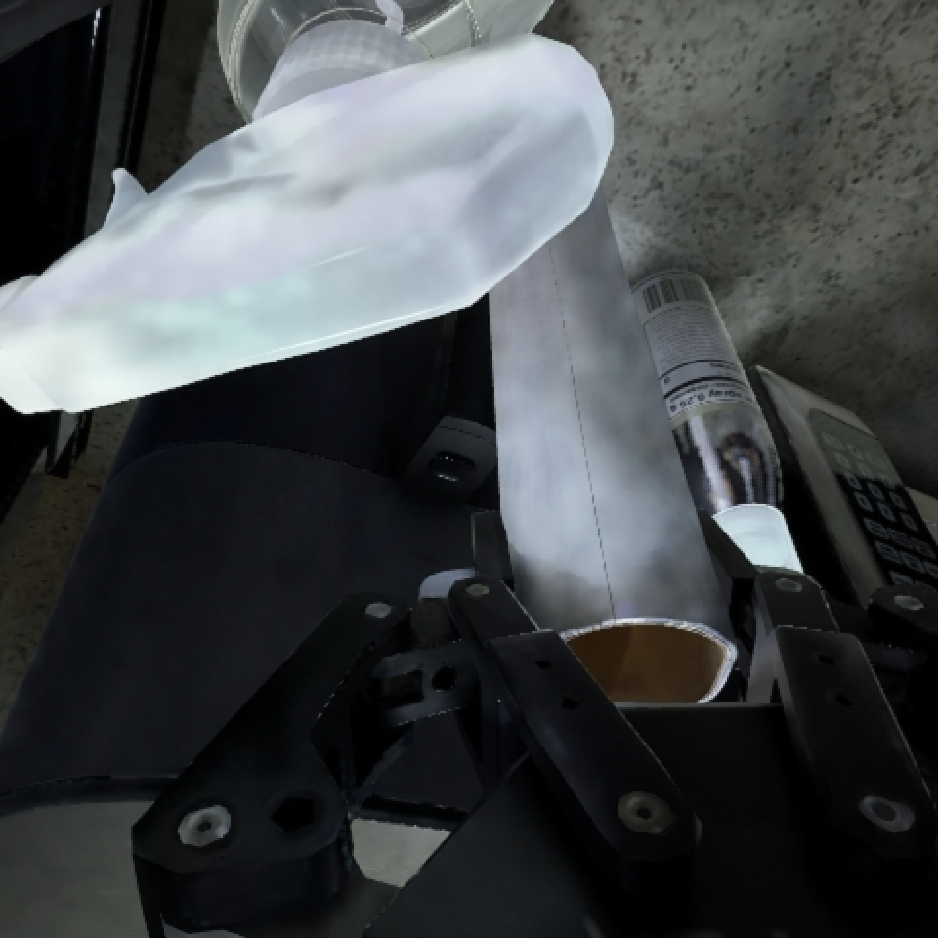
Can you confirm the point at (395,489) lies to the right of the end effector? Answer yes or no.

No

Give me the range from the camera to the point at (749,192). [cm] Round it. Leave out the unit.

35

Say whether the arm needs to shift left or right to align with the point at (4,509).

left

how far do I still have to push forward to be even with the point at (4,509)
[cm] Round it. Leave out the unit.

18

